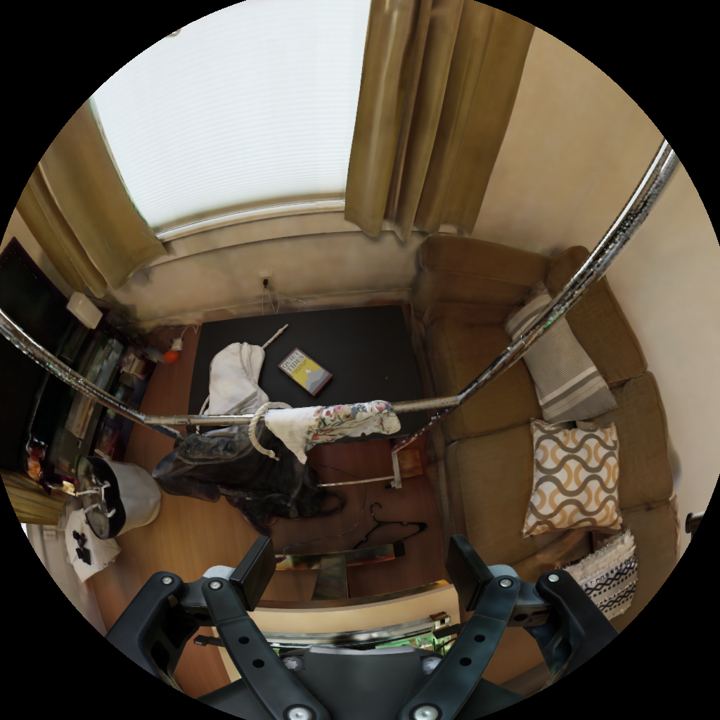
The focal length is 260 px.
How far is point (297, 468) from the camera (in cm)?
81.5
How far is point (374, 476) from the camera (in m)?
1.21
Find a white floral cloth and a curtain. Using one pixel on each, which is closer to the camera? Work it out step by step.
White floral cloth: pixel (357, 419), depth ≈ 47.7 cm
Curtain: pixel (422, 167), depth ≈ 64.4 cm
Depths: 47.7 < 64.4
Answer: white floral cloth
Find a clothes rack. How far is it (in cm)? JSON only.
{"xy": [518, 349], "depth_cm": 30.7}
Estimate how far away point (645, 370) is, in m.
0.63
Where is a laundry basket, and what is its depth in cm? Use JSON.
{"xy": [108, 486], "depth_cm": 67.2}
